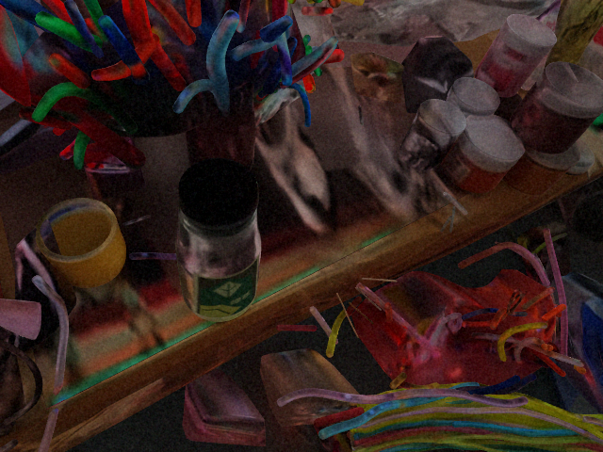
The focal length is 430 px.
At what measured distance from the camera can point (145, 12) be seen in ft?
0.809

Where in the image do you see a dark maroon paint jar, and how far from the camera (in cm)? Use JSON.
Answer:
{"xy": [542, 116], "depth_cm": 40.3}

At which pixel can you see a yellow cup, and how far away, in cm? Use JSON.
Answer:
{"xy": [81, 241], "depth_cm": 33.6}

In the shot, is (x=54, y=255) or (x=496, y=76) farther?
(x=496, y=76)

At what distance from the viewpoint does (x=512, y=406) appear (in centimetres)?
35.3

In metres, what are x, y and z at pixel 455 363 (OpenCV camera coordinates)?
(0.155, 0.138, 0.430)

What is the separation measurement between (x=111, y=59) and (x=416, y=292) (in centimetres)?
38.2

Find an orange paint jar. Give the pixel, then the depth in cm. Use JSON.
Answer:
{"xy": [492, 140], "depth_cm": 42.0}

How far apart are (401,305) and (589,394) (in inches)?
8.34

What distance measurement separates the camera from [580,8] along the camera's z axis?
0.523 metres

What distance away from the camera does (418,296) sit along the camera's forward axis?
1.577ft

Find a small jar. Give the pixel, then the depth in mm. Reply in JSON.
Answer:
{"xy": [486, 97], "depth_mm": 444}

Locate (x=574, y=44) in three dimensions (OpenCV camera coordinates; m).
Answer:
(0.353, -0.234, 0.552)

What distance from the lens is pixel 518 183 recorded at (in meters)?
0.458

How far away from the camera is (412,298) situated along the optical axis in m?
0.480

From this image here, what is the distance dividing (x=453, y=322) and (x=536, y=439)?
0.413 feet

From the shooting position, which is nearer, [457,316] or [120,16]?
[120,16]

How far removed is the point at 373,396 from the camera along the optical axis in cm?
34.3

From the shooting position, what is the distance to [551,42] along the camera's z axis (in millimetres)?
424

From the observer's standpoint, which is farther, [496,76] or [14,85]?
[496,76]

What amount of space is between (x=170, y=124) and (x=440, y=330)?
0.329 metres
